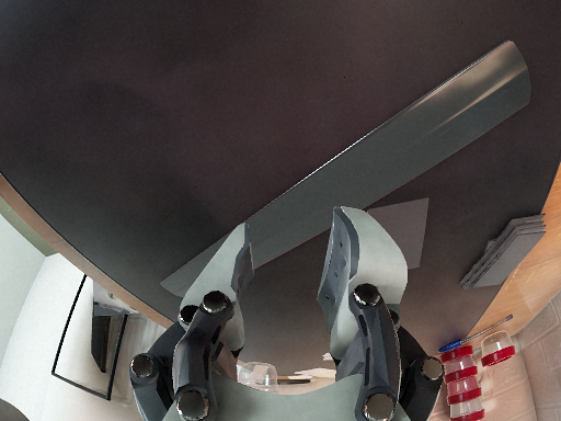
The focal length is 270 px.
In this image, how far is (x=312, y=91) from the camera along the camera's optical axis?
10.6cm

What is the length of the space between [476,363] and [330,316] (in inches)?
24.20

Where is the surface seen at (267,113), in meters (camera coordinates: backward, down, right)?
(-0.115, -0.042, -0.005)

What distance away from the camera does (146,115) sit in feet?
0.377

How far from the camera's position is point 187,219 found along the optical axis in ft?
0.549

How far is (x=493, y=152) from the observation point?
0.118 meters

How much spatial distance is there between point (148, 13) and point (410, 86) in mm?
113

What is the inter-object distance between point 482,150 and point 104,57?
0.636ft

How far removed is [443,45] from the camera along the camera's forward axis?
8.4cm

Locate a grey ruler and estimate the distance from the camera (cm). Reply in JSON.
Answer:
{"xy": [450, 110], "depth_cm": 10.2}

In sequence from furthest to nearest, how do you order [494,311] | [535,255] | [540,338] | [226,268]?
[540,338] → [494,311] → [535,255] → [226,268]

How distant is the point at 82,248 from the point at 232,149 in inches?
7.33

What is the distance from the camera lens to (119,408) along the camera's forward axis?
0.665m

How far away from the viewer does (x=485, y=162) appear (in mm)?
123

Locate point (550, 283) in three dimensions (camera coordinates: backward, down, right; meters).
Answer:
(-0.247, 0.105, 0.389)

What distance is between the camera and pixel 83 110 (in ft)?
0.361

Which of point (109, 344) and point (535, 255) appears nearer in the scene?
point (535, 255)

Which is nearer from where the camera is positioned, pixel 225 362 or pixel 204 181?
pixel 225 362
